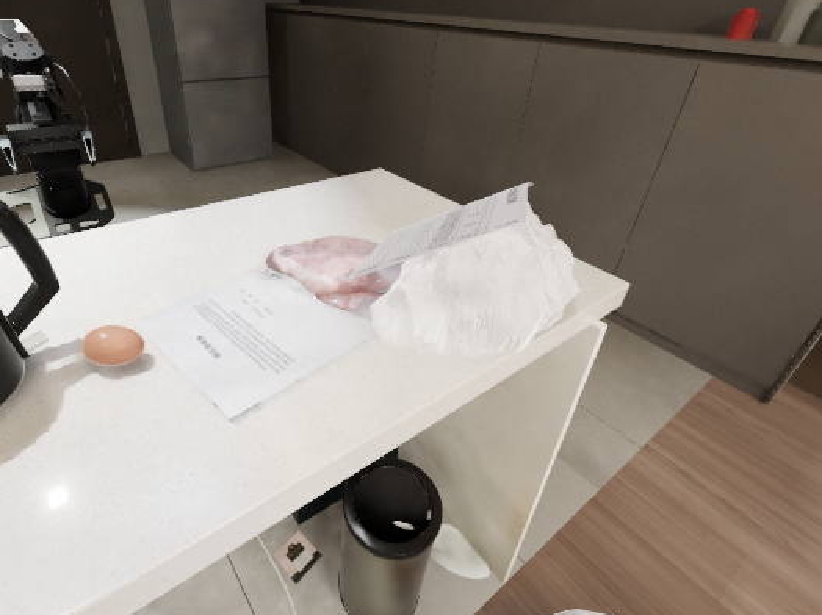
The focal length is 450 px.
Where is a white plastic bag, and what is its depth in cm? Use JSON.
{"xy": [515, 290], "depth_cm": 48.0}
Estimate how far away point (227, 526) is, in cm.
35.0
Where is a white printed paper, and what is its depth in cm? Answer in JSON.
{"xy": [288, 327], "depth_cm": 54.7}
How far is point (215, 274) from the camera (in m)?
0.650
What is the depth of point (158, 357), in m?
0.501
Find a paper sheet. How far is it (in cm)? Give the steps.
Pixel: (398, 243)
Edges: (364, 260), (526, 202)
Span in pixels = √((526 - 364)² + (260 - 202)²) = 172 px
Physical span ≈ 20.7 cm
Distance = focal length · physical span / span in pixels = 450 · 20.7 / 172 = 54.2 cm
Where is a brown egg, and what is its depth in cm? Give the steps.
Pixel: (99, 348)
Edges: (112, 325), (112, 366)
Span in pixels = 366 - 325 = 41 px
Physical span ≈ 4.2 cm
Distance = focal length · physical span / span in pixels = 450 · 4.2 / 41 = 46.1 cm
